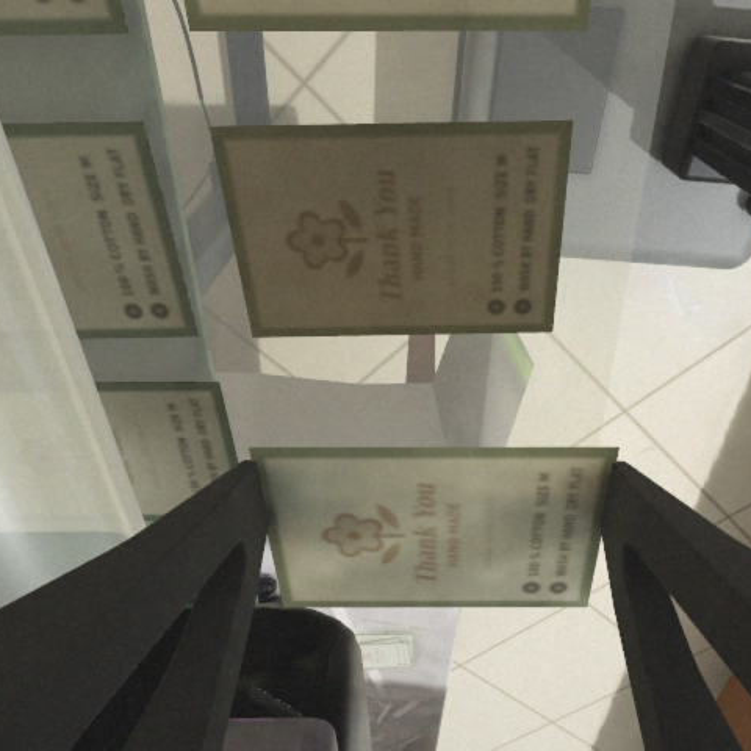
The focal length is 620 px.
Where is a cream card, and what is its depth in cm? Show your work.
Location: (335, 266)
Opposite edges: (231, 231), (562, 226)
Size in the image = √((562 − 231)² + (231 − 226)²) = 331 px
Real size ≈ 6.3 cm
Distance from the camera = focal length × real size ÷ size in the image = 620 × 6.3 ÷ 331 = 11.8 cm
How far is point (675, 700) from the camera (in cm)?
9.2
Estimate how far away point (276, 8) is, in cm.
9.8
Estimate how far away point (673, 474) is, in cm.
144.0
